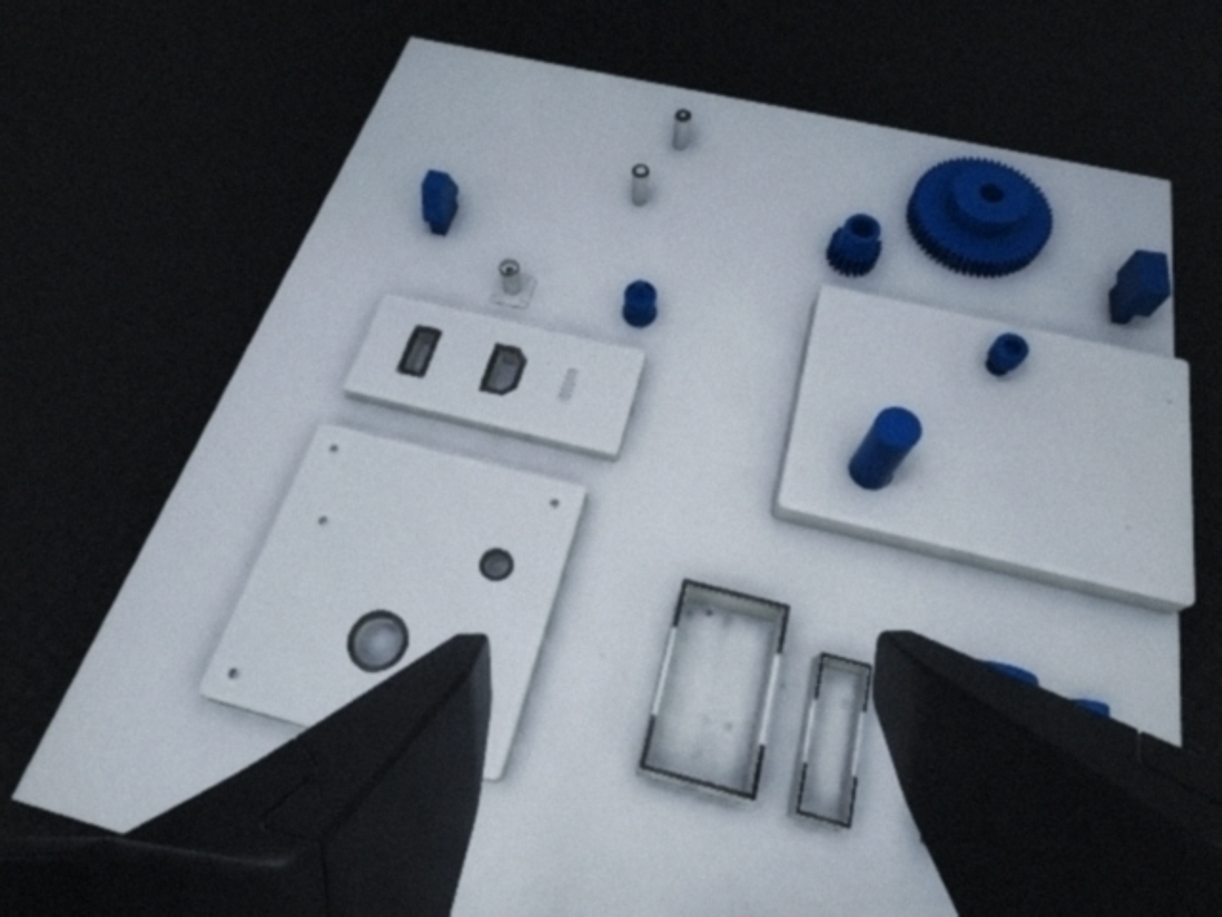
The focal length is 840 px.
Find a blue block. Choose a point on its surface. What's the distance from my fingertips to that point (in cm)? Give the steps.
Where the fingertips would meet: at (682, 671), depth ≈ 11.1 cm
Blue block: at (434, 197), depth ≈ 36.8 cm
Forward = object depth - fingertip depth = 36.8 - 11.1 = 25.7 cm
Right of the fingertips ≈ -8.6 cm
Down from the fingertips ≈ -14.2 cm
Distance = √(forward² + right² + down²) = √(25.7² + (-8.6)² + (-14.2)²) = 30.6 cm
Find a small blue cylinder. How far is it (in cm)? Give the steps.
Location: (1003, 354)
Edge pixels: (989, 371), (1022, 338)
Apparent size = √((1022 - 989)² + (371 - 338)²) = 47 px
Real size ≈ 1.8 cm
Depth = focal length · real size / apparent size = 840 · 1.8 / 47 = 32.2 cm
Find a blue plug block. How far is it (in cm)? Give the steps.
Location: (1127, 300)
Edge pixels: (1139, 250), (1139, 315)
Apparent size = 315 - 250 = 65 px
Real size ≈ 2.6 cm
Depth = focal length · real size / apparent size = 840 · 2.6 / 65 = 33.6 cm
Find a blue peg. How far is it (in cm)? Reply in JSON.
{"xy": [875, 459], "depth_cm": 29.9}
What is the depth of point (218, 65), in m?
0.441
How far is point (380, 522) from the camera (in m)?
0.318
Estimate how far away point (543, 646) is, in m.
0.306
